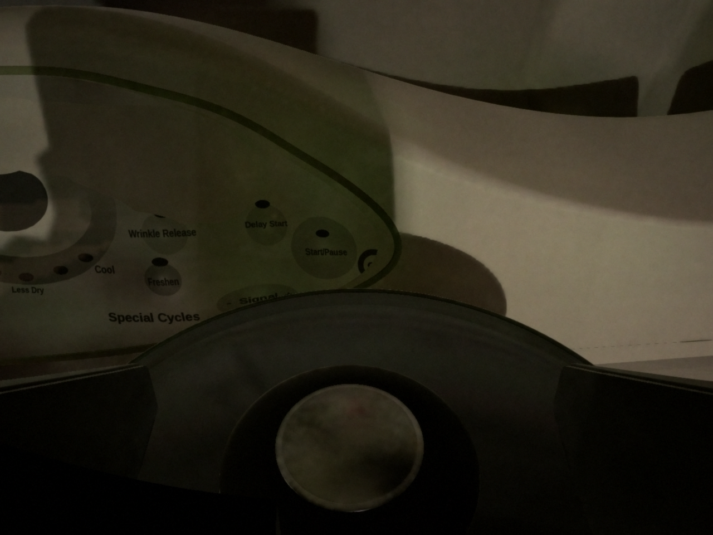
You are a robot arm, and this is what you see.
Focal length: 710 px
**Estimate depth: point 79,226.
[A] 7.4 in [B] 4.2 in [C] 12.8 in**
[C] 12.8 in

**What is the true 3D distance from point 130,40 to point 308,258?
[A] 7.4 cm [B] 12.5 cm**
[B] 12.5 cm

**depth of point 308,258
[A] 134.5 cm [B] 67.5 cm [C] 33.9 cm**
[C] 33.9 cm

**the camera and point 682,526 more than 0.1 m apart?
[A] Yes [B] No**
[B] No

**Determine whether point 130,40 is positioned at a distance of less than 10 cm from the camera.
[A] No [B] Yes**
[A] No

